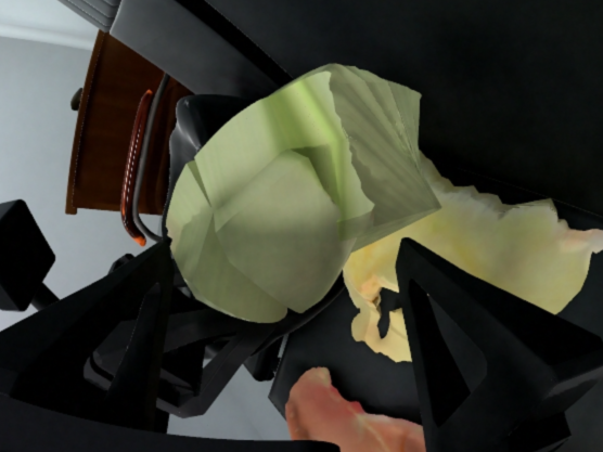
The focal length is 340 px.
<question>Please give distance of the spot at pixel (364, 412) from the spot at pixel (106, 127). [centimetres] Roughly is fine.</question>
<answer>92 cm</answer>
<question>Estimate the distance between the camera and the pale green towel near (334, 159). [centimetres] Roughly is fine.</question>
<answer>11 cm</answer>
<question>Would you say the spot at pixel (486, 227) lies more than 10 cm from where the camera is?</question>
<answer>yes</answer>
<question>From this vantage point, how far off is the spot at pixel (582, 169), in centimetres? Roughly is fine.</question>
<answer>19 cm</answer>
<question>From the camera, how far is the spot at pixel (467, 392), in centimetres? Roughly is fine.</question>
<answer>9 cm</answer>
